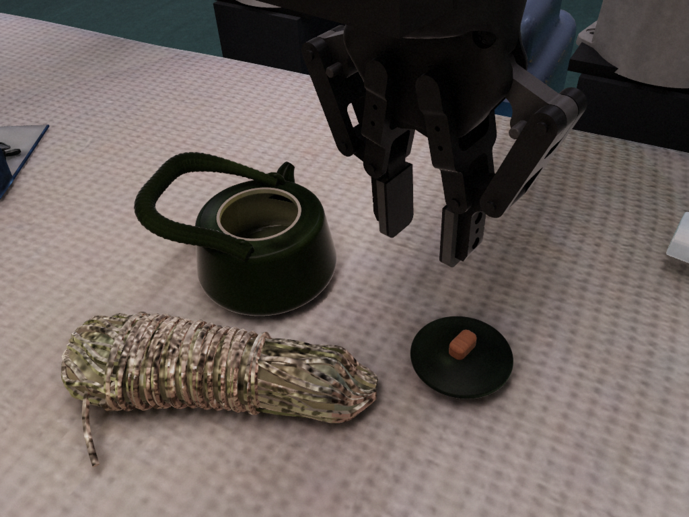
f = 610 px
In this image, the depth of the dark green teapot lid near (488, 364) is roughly 36 cm.
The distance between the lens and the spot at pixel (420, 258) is 45 cm.
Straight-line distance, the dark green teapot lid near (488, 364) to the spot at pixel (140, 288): 25 cm.
